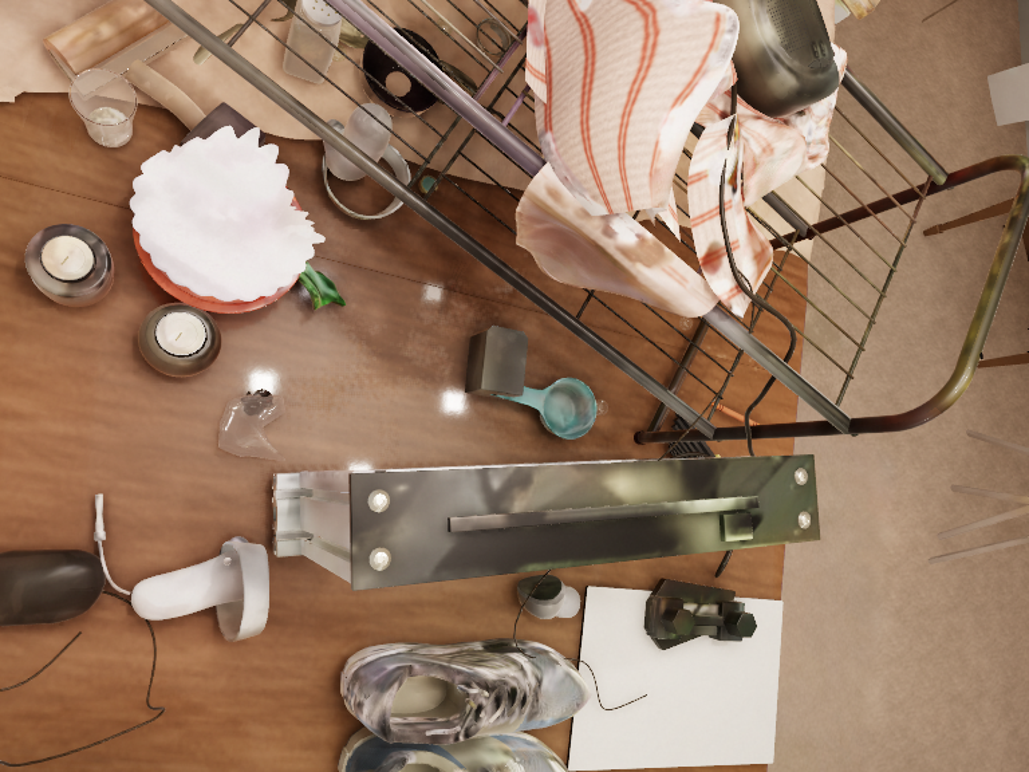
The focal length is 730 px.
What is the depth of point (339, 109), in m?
0.79
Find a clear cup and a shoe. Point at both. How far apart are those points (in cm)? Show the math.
Clear cup: at (110, 90), depth ≈ 66.5 cm
Shoe: at (508, 696), depth ≈ 70.7 cm
Gap across the image ≈ 67.3 cm
Depth gap = 70.7 - 66.5 = 4.2 cm
Total distance = √(gap across the image² + depth gap²) = √(67.3² + 4.2²) = 67.4 cm
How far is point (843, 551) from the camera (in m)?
2.08
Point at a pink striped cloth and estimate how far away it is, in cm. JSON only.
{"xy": [608, 160], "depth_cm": 49.2}
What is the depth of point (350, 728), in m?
0.73
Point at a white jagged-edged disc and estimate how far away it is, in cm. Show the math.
Pixel: (215, 184)
Edge pixels: (182, 144), (261, 296)
Span in the image = √((261 - 182)² + (296 - 144)²) = 171 px
Real span ≈ 14.9 cm
Distance = focal length × real span / span in the image = 730 × 14.9 / 171 = 63.6 cm
